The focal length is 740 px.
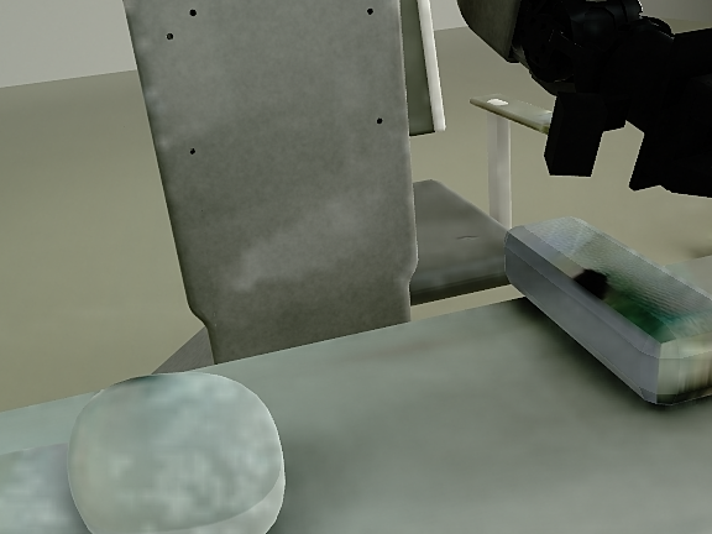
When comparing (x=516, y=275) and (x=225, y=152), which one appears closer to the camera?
(x=516, y=275)

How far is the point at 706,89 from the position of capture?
40.1 centimetres

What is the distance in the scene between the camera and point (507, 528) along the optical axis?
22.2 cm

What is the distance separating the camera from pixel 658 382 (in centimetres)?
25.8

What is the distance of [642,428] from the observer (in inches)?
10.17

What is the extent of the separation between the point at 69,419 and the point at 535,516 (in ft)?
0.616

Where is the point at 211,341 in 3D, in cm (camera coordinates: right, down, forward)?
(-11.1, 5.8, 57.0)

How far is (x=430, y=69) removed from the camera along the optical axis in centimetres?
146.8

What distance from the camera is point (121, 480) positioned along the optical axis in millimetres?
192

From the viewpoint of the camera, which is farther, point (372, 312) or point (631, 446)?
point (372, 312)

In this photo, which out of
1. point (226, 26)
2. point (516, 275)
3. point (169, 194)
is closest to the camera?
point (516, 275)

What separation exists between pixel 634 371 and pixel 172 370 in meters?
0.756

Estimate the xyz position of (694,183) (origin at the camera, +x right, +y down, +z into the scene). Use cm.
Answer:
(19.6, -4.8, 42.5)

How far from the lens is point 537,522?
223 mm

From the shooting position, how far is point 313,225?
55.4 centimetres

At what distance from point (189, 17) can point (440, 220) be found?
2.736ft

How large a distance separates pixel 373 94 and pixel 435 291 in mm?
610
